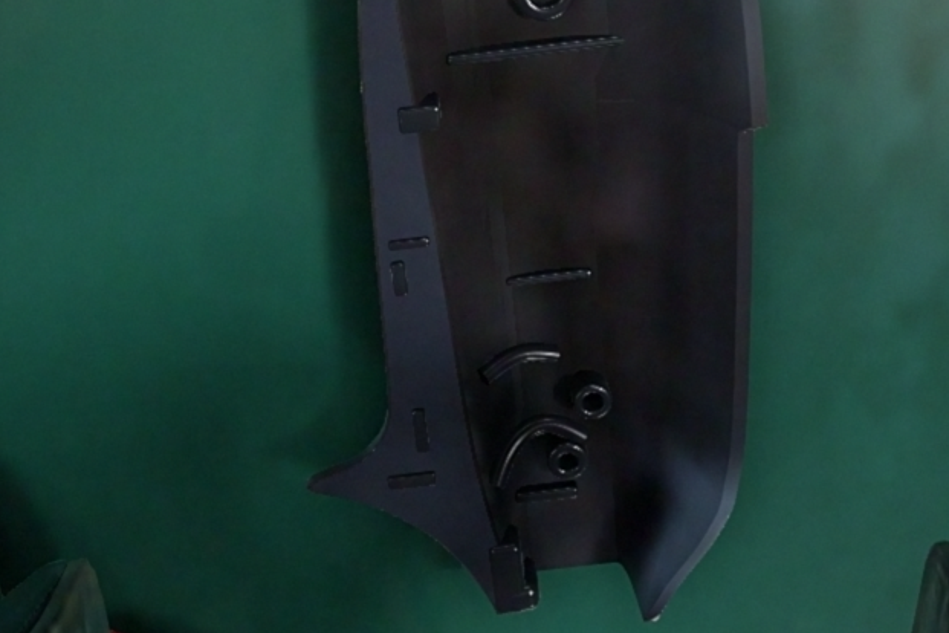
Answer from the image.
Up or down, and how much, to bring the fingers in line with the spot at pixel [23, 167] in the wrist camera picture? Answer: up by 9 mm
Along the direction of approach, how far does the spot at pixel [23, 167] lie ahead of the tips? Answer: 56 mm
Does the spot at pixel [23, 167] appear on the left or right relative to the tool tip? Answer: left
